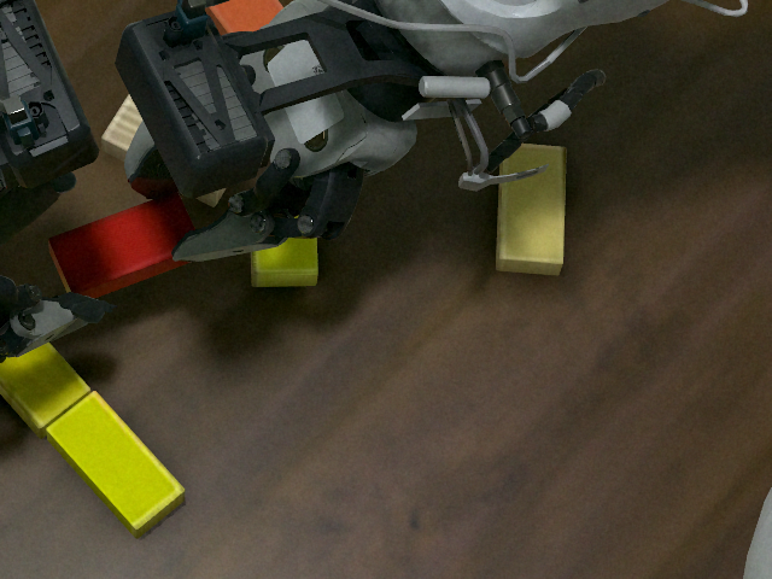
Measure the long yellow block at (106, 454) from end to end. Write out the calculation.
True span ≈ 6.3 cm
Opposite edges: (68, 411), (163, 517)
Apparent span = √((163 - 68)² + (517 - 411)²) = 142 px
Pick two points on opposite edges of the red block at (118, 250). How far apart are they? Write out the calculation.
True span ≈ 6.2 cm
Opposite edges: (59, 272), (192, 223)
Apparent span = √((192 - 59)² + (272 - 223)²) = 142 px
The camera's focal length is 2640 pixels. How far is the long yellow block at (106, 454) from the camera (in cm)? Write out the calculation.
Depth = focal length · true span / apparent span = 2640 · 6.3 / 142 = 117.1 cm
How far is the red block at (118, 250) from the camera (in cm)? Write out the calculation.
Depth = focal length · true span / apparent span = 2640 · 6.2 / 142 = 115.3 cm
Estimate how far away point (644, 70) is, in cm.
126.3
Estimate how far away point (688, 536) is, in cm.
117.2
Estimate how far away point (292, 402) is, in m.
1.18
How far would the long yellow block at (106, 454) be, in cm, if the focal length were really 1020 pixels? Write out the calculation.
Depth = focal length · true span / apparent span = 1020 · 6.3 / 142 = 45.3 cm
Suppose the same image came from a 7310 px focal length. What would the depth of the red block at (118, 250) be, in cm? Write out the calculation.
Depth = focal length · true span / apparent span = 7310 · 6.2 / 142 = 319.2 cm
